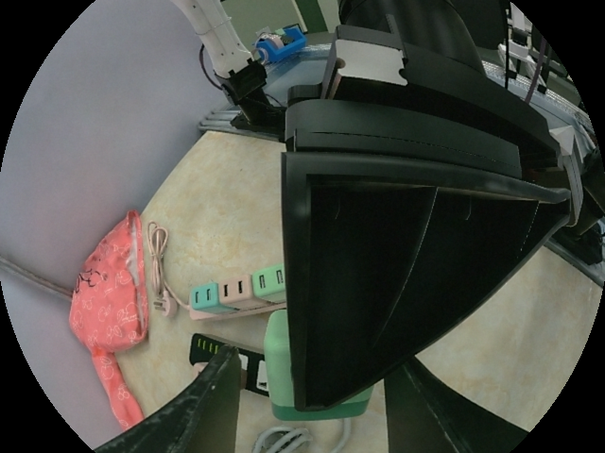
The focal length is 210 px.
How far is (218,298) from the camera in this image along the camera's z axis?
197mm

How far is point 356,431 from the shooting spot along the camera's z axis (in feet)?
0.49

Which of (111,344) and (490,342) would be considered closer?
(490,342)

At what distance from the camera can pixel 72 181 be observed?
32.3 centimetres

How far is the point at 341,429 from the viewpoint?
0.15 m

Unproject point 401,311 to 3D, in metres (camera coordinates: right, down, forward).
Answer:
(0.027, 0.023, 0.050)

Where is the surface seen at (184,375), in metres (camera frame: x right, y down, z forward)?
(-0.185, 0.234, 0.239)

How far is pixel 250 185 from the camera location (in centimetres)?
36.3

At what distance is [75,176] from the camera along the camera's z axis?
32.6cm

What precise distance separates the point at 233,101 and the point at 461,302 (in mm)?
441

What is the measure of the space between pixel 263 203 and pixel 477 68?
320mm

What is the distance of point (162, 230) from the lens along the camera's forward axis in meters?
0.39

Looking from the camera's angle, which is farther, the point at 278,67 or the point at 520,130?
the point at 278,67

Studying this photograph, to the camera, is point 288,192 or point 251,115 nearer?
point 288,192

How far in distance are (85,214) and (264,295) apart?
2.114 ft

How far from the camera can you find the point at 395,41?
0.064 feet

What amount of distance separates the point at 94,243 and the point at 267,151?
61.9 centimetres

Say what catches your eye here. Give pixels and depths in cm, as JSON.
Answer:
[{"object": "teal plug", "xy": [204, 300], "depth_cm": 19.8}, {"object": "pink plug", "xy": [243, 291], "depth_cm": 18.8}, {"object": "bundled pink cord", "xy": [159, 238], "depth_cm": 37.8}, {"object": "coral pink patterned garment", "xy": [104, 327], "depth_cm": 28.8}]
